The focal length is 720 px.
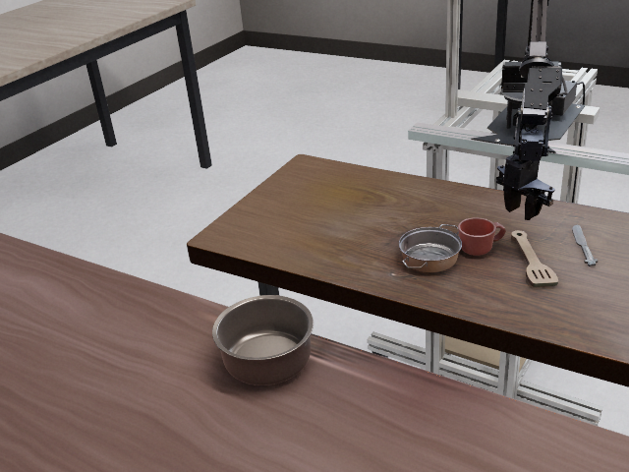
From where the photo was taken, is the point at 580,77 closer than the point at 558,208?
No

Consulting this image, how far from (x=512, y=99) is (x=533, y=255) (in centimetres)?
36.0

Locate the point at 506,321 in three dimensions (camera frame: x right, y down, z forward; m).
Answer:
(0.274, 0.121, 1.040)

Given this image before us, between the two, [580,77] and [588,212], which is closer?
[588,212]

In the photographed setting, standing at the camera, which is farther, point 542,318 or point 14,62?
point 14,62

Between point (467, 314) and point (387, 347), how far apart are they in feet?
3.045

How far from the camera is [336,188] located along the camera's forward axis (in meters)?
1.419

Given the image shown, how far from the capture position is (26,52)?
95.22 inches

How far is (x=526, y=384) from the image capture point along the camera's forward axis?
5.920 feet

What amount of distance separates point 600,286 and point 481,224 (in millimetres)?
210

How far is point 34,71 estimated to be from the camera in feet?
7.605

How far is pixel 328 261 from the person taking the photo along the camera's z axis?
120.4 cm

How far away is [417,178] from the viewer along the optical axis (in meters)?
1.428

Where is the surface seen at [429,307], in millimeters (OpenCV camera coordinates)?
(172, 106, 1080)

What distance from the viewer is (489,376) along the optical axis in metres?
1.783

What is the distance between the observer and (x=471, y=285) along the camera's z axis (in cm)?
111.7

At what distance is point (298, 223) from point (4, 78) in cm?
139.3
